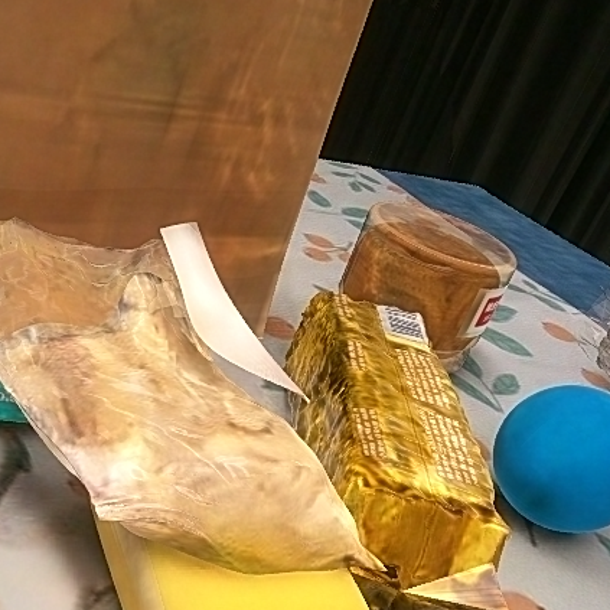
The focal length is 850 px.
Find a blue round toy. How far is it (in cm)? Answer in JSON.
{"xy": [581, 433], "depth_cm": 33.6}
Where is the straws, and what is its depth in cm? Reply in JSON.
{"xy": [606, 333], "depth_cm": 51.4}
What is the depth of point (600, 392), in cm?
35.0
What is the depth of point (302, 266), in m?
0.55
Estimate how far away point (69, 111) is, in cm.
30.0
